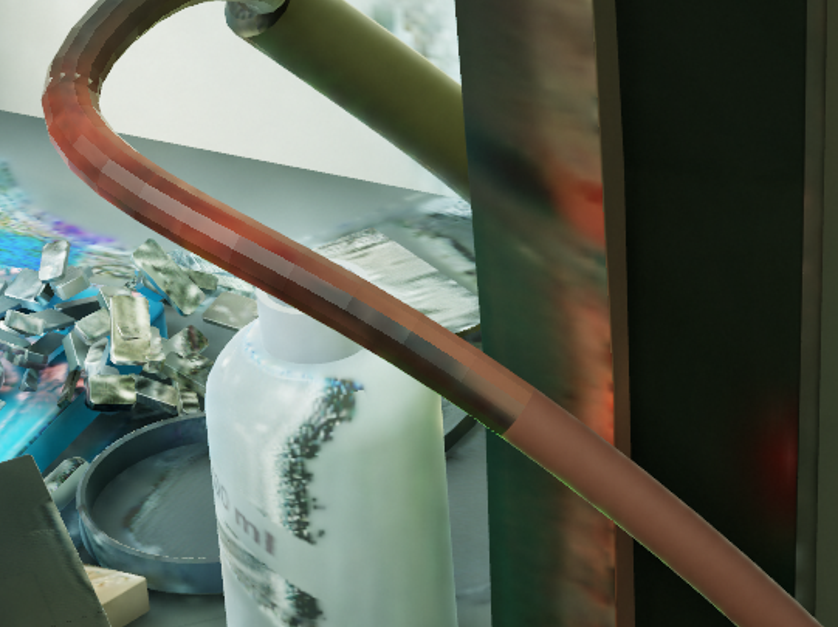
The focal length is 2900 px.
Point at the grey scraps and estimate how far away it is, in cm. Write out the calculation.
Position in the image: (20, 327)
Edges: (6, 360), (64, 314)
Apparent size = √((64 - 6)² + (360 - 314)²) = 74 px
Real size ≈ 1.5 cm
Depth = focal length · real size / apparent size = 2900 · 1.5 / 74 = 58.8 cm
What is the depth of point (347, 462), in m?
0.45
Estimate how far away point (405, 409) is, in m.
0.45
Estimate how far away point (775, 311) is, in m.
0.27
